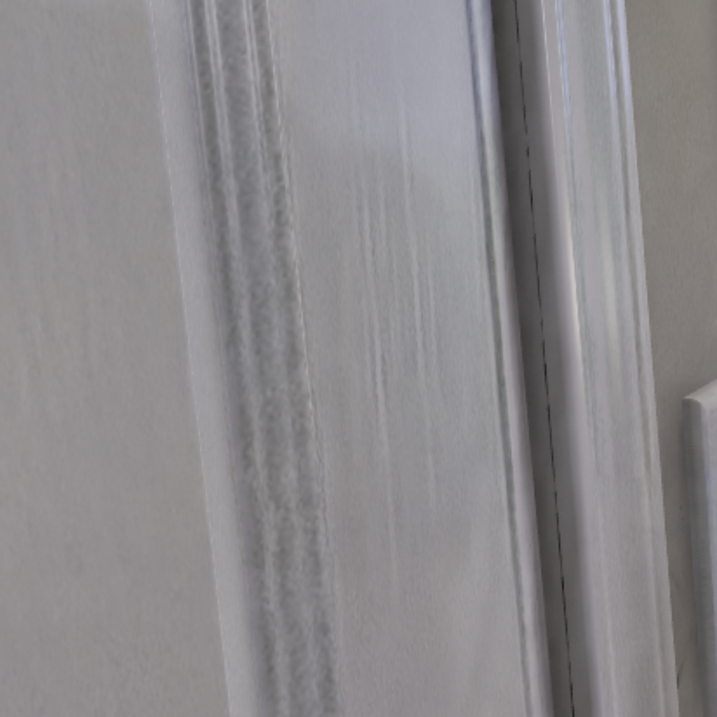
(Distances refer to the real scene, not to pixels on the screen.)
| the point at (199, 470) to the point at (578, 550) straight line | 18.0 cm |
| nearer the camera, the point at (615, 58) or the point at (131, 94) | The point at (131, 94) |
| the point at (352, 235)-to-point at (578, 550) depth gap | 8.8 cm |
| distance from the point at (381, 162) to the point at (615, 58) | 12.3 cm |
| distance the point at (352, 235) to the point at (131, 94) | 8.9 cm |
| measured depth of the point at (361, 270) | 37.8 cm |
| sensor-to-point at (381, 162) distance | 38.9 cm |
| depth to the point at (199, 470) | 31.4 cm |
